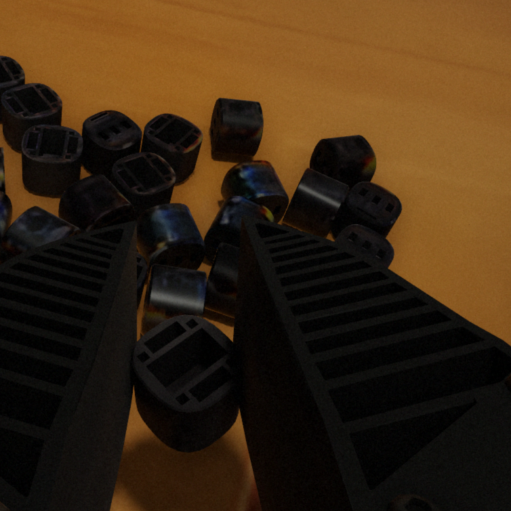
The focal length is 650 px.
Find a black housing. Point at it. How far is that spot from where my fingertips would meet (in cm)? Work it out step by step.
Where the fingertips would meet: pixel (186, 300), depth ≈ 10.1 cm
Black housing: pixel (181, 359), depth ≈ 10.2 cm
Ahead = object depth - fingertip depth = 10.2 - 10.1 = 0.1 cm
Right of the fingertips ≈ -0.1 cm
Down from the fingertips ≈ 0.9 cm
Total distance = √(ahead² + right² + down²) = √(0.1² + (-0.1)² + 0.9²) = 0.9 cm
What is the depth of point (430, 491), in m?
0.05
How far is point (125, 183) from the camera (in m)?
0.17
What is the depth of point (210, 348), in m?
0.10
